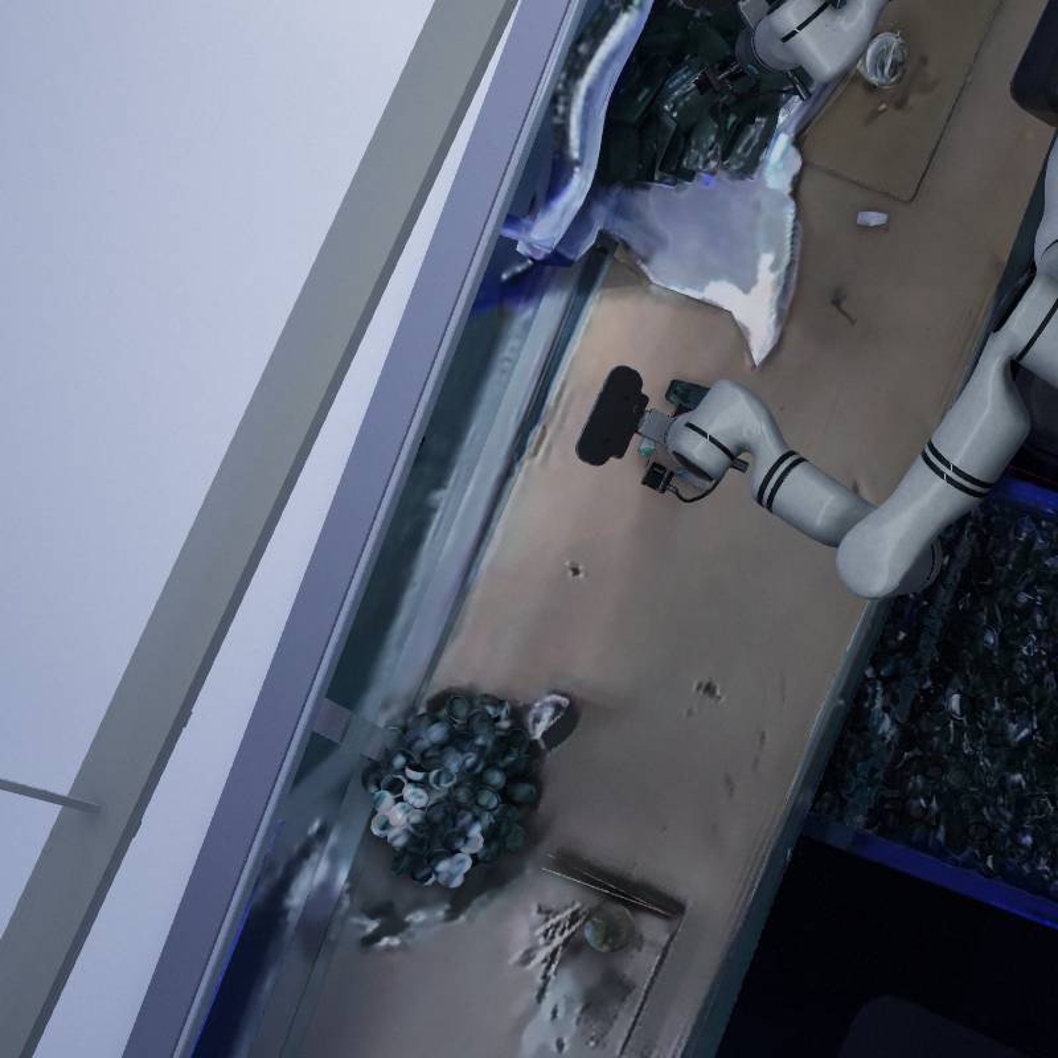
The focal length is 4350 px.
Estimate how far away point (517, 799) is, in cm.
427.9
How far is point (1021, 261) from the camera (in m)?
4.342
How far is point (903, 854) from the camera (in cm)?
446.9
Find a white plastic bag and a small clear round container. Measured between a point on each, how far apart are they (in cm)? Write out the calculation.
White plastic bag: pixel (755, 229), depth: about 435.9 cm
Small clear round container: pixel (888, 57), depth: about 434.9 cm
Difference in the image plane: about 21.6 cm
Depth difference = 435.9 - 434.9 = 1.0 cm
Total distance = sqrt(difference in the image plane^2 + depth difference^2) = sqrt(21.6^2 + 1.0^2) = 21.6 cm
